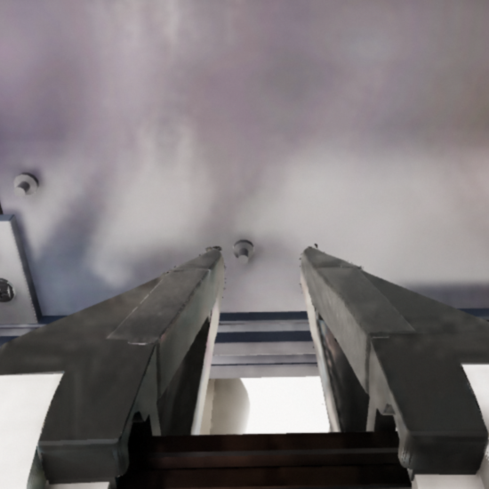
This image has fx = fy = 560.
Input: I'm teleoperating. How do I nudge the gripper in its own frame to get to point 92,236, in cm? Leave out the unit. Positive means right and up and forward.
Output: -6.7, -1.9, 5.7
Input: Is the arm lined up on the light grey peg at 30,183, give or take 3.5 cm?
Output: no
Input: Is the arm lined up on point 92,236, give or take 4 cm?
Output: no
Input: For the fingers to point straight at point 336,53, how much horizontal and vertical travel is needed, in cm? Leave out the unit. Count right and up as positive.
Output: 2.5, 5.0
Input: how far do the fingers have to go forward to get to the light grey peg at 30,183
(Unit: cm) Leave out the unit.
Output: 5.3
